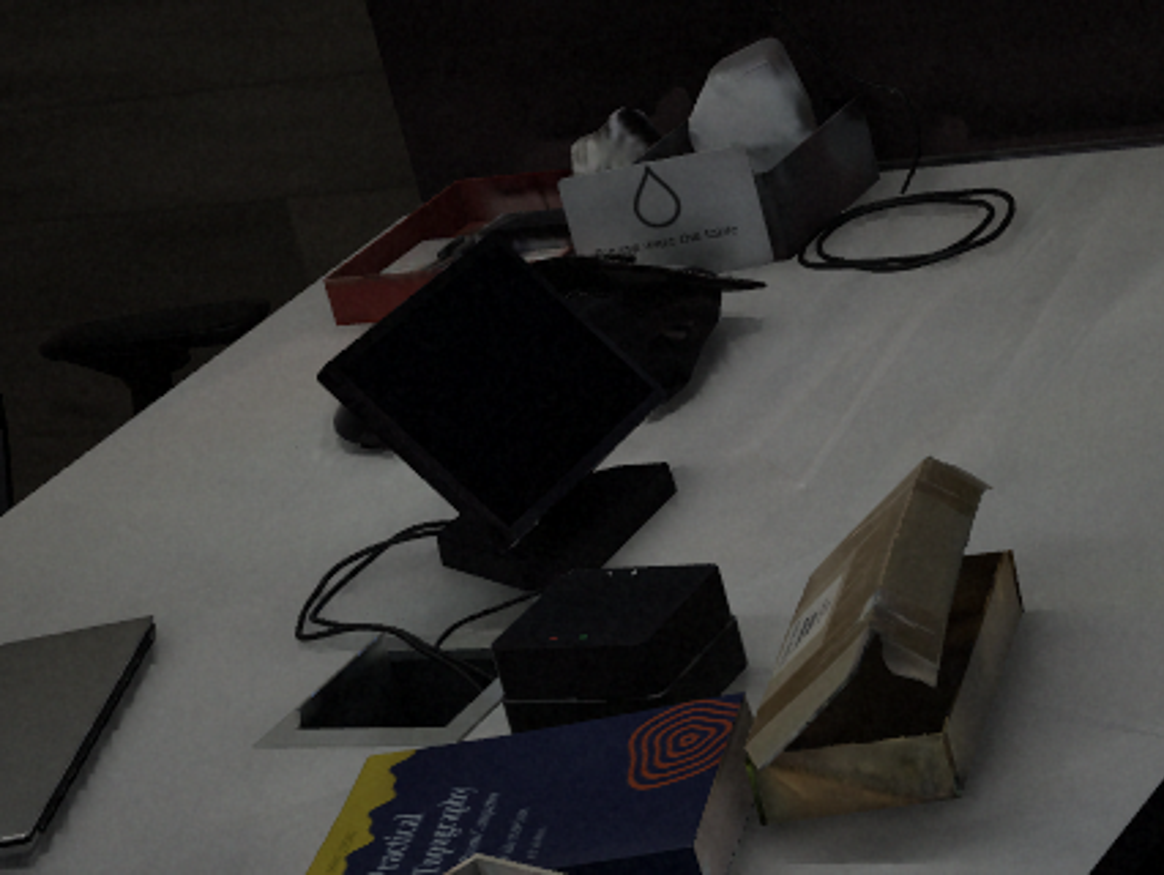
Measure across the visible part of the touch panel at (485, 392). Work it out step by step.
Physical span ≈ 22.9 cm
Endpoints: (410, 298), (614, 553)
Span in the image = √((614 - 410)² + (553 - 298)²) = 327 px
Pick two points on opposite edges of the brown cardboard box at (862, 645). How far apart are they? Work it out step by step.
Physical span ≈ 13.6 cm
Endpoints: (789, 621), (996, 691)
Span in the image = √((996 - 789)² + (691 - 621)²) = 219 px
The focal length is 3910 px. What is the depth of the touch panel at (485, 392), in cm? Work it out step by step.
Distance from the camera = focal length · physical span / span in the image = 3910 · 22.9 / 327 = 273.8 cm
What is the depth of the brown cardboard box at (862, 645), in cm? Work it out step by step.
Distance from the camera = focal length · physical span / span in the image = 3910 · 13.6 / 219 = 242.8 cm
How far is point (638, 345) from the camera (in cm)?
300.7
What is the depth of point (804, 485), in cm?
275.3
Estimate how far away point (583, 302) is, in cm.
310.6
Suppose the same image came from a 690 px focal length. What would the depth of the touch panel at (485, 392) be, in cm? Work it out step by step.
Distance from the camera = focal length · physical span / span in the image = 690 · 22.9 / 327 = 48.3 cm
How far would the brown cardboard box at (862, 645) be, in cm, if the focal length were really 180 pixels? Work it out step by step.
Distance from the camera = focal length · physical span / span in the image = 180 · 13.6 / 219 = 11.2 cm
